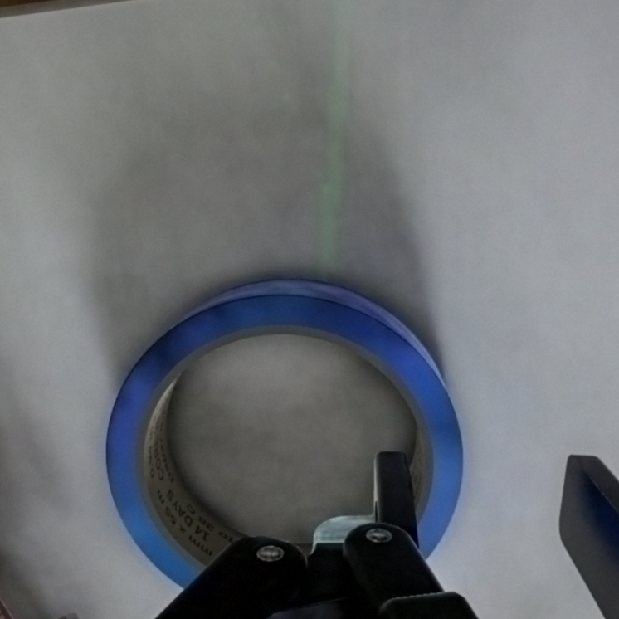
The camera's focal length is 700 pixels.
how far should the hand go to the side and up or down to be in front of the spot at (502, 266)
Answer in m. Use a full sentence.
To aim the arm at the spot at (502, 266), jog it 0.011 metres to the right and 0.046 metres up.

Say the depth of the spot at (502, 266). Answer in m. Use a full sentence.
The spot at (502, 266) sits 0.197 metres from the camera.

How far ahead of your fingertips is the spot at (225, 54), counting only the way the gripper faces? Answer in m. Use a full sentence.
Ignoring sideways offset, the spot at (225, 54) is ahead of the fingertips along the gripper's pointing direction by 0.046 metres.

In the end effector's frame, what displacement reaches the spot at (143, 491)? Answer in m. Use a full sentence.
In the tool frame, the spot at (143, 491) is offset from the fingertips by 0.088 metres to the left, 0.013 metres down and 0.021 metres forward.

The spot at (225, 54): left or right of the hand? Use a full sentence.
The spot at (225, 54) lies to the gripper's left.

Please tell me how far I should go up or down in the gripper frame to center on the spot at (225, 54). Answer in m. Use a full sentence.
To line the gripper up with the spot at (225, 54) in its own frame, it must move 0.102 metres up.

